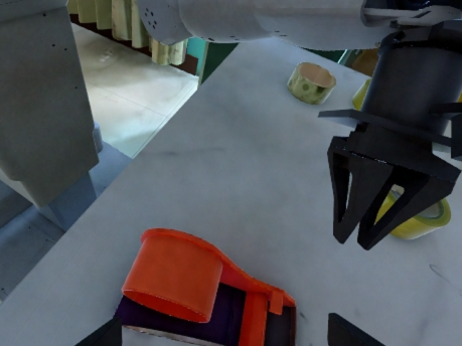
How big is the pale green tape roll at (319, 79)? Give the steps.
Actual size ≈ 8.6 cm
Edge pixels: (293, 73), (329, 94)
Size in the image = sqrt((329 - 293)^2 + (94 - 73)^2) = 42 px
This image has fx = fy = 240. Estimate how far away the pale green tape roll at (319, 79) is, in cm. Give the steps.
Distance from the camera = focal length * actual size / size in the image = 240 * 8.6 / 42 = 49.1 cm
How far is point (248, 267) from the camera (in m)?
0.27
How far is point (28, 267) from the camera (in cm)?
62.6
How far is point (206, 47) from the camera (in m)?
1.09
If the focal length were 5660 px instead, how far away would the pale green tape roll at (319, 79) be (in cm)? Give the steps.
Distance from the camera = focal length * actual size / size in the image = 5660 * 8.6 / 42 = 1159.0 cm
